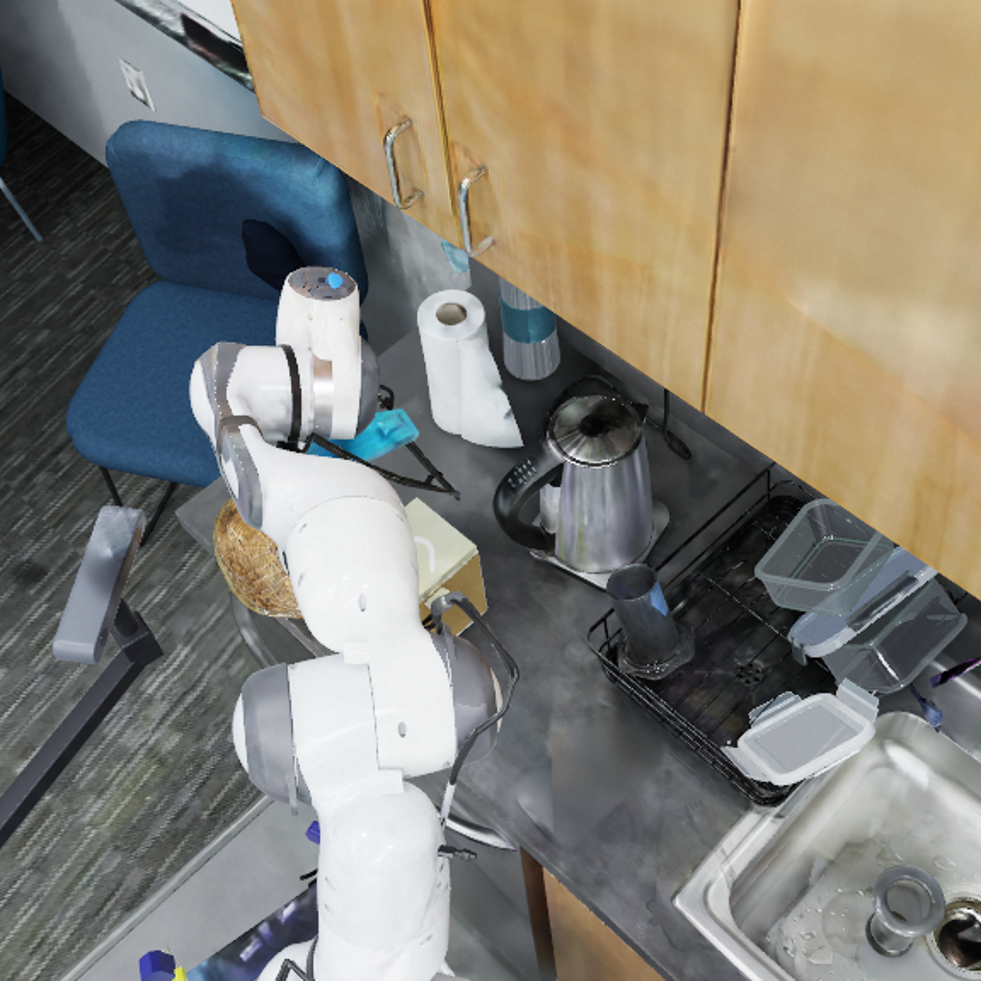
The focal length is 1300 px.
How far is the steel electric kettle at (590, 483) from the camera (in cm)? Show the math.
True size ≈ 19.8 cm
Edge pixels: (499, 483), (650, 483)
Apparent size = 650 - 499 = 151 px
Depth = focal length · true size / apparent size = 1300 · 19.8 / 151 = 170.5 cm
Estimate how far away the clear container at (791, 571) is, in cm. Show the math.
True size ≈ 13.2 cm
Edge pixels: (781, 534), (863, 593)
Apparent size = √((863 - 781)² + (593 - 534)²) = 101 px
Depth = focal length · true size / apparent size = 1300 · 13.2 / 101 = 169.9 cm
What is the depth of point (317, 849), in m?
2.453
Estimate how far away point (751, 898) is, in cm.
163.6
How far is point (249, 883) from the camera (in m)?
2.418
